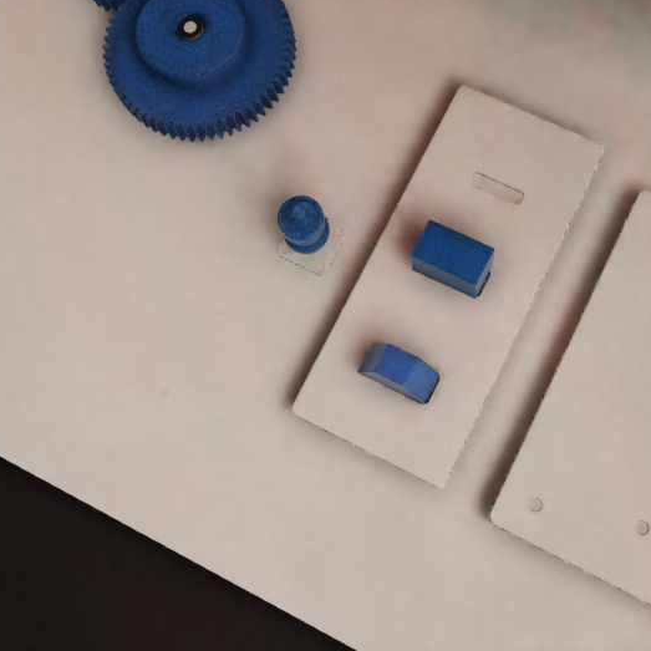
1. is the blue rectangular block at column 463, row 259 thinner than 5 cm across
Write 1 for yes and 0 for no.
1
